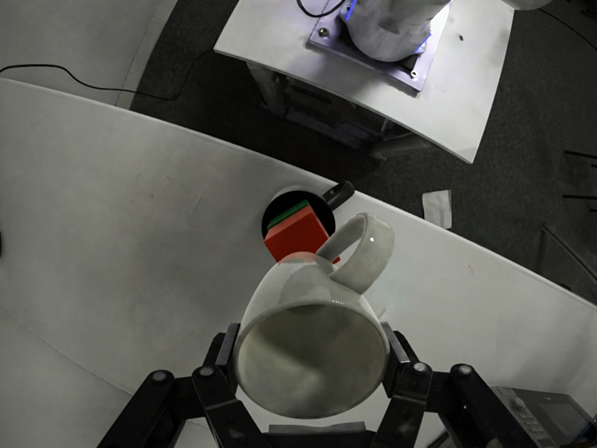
Prompt: For the napkin at column 433, row 207 and the spot at pixel column 494, row 425, how much farther from the camera is the first? Use a full sentence.
Response: Along the viewing axis, the napkin at column 433, row 207 lies beyond the spot at pixel column 494, row 425 by 125.0cm.

Prompt: Estimate the camera's range to the green block at column 301, row 205. Use a full sentence.
Response: Measured from the camera, the green block at column 301, row 205 is 30.7cm away.

Prompt: The grey metal bar at column 569, row 249 and the white mug at column 308, row 356: which one is nearer to the camera? Use a full sentence.
Response: Comparing the grey metal bar at column 569, row 249 and the white mug at column 308, row 356, the smaller distance from the camera belongs to the white mug.

Prompt: distance camera the spot at pixel column 427, row 215
Use a full sentence.
Response: Along the camera's viewing axis, the spot at pixel column 427, row 215 is 131.9cm out.

Prompt: Is it the case that the spot at pixel column 166, row 216 is closer to the camera than the spot at pixel column 246, row 55? Return a boolean.
Response: true

Prompt: Is it the spot at pixel column 64, row 395 or the spot at pixel column 148, row 67 that's farther from the camera? Use a full sentence.
Response: Ranking the spot at pixel column 64, row 395 and the spot at pixel column 148, row 67 by depth, the farther comes out as the spot at pixel column 148, row 67.

Prompt: For this image, determine the depth of the spot at pixel column 400, row 408. Use a full sentence.
Response: The distance from the camera to the spot at pixel column 400, row 408 is 7.5cm.

